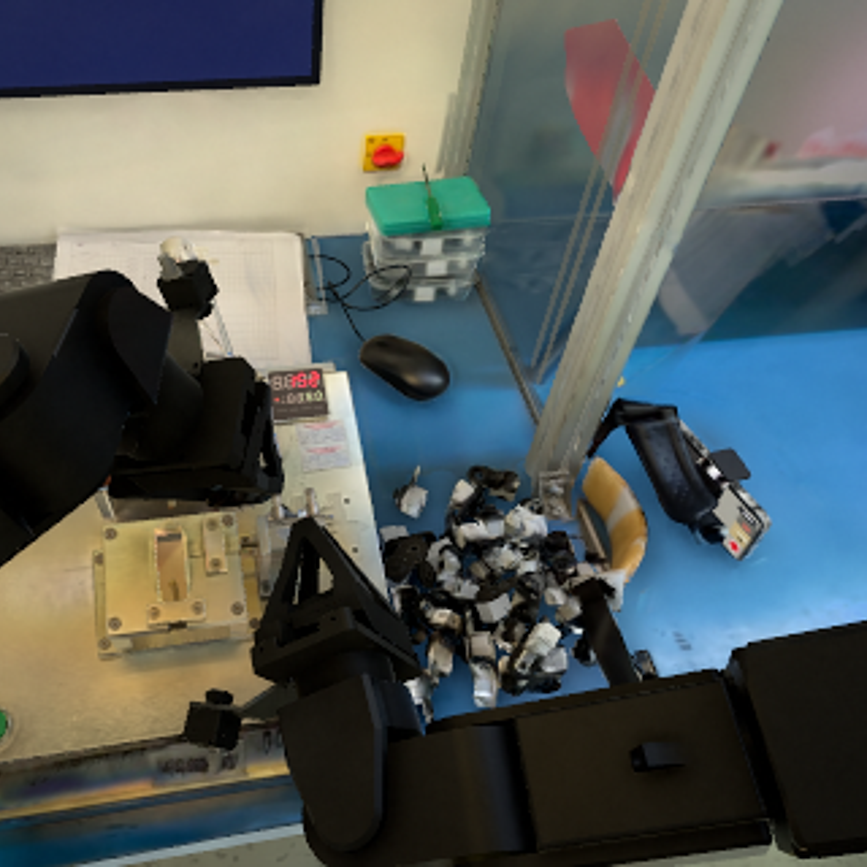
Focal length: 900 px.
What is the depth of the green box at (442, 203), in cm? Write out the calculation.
Actual size ~ 14.0 cm
Edge pixels: (368, 213), (484, 198)
Size in the image = sqrt((484 - 368)**2 + (213 - 198)**2) = 117 px
Distance from the camera = focal length * actual size / size in the image = 900 * 14.0 / 117 = 107.7 cm
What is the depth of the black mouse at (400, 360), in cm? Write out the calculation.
Actual size ~ 10.5 cm
Edge pixels: (371, 338), (443, 392)
Size in the image = sqrt((443 - 371)**2 + (392 - 338)**2) = 90 px
Distance from the camera = focal length * actual size / size in the image = 900 * 10.5 / 90 = 105.0 cm
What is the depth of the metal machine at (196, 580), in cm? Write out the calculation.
Actual size ~ 13.2 cm
Edge pixels: (95, 592), (270, 572)
Size in the image = sqrt((270 - 95)**2 + (592 - 572)**2) = 176 px
Distance from the camera = focal length * actual size / size in the image = 900 * 13.2 / 176 = 67.5 cm
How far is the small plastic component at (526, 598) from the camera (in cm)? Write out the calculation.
Actual size ~ 4.7 cm
Edge pixels: (520, 622), (533, 572)
Size in the image = sqrt((533 - 520)**2 + (622 - 572)**2) = 52 px
Distance from the camera = focal length * actual size / size in the image = 900 * 4.7 / 52 = 81.3 cm
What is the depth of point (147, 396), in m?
0.436
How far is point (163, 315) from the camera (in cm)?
45.5
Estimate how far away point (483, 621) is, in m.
0.810
